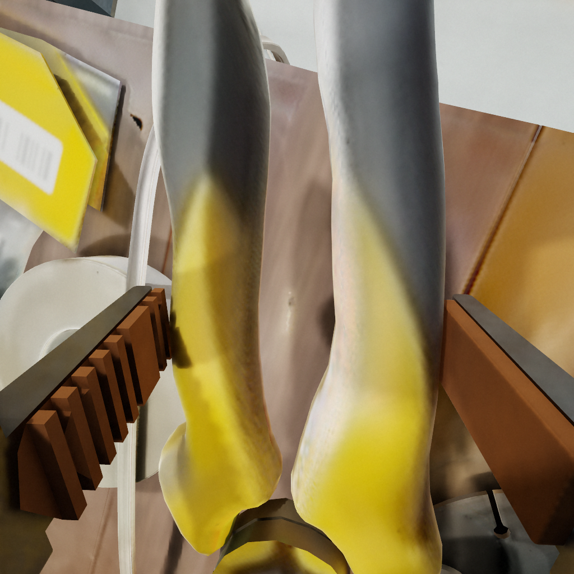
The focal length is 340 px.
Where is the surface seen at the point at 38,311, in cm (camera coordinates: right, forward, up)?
(-9.5, 13.2, -0.9)

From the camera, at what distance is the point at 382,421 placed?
6.1 centimetres

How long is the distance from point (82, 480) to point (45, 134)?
13.0 centimetres

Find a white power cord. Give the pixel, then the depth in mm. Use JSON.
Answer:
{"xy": [138, 251], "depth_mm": 117}

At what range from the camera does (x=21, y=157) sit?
0.422ft

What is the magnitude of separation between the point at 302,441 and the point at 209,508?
0.024 m

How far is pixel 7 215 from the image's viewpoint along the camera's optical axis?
13.6cm

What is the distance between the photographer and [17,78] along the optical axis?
128mm

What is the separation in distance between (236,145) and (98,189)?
0.101 m

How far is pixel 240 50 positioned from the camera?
2.45 inches

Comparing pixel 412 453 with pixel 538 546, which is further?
pixel 538 546

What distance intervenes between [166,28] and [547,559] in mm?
182

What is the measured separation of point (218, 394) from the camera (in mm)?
69

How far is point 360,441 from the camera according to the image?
62 mm

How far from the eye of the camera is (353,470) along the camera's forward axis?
2.49 inches

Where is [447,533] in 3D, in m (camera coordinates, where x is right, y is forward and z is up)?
(0.057, 0.121, -0.087)

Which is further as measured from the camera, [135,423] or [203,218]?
[135,423]
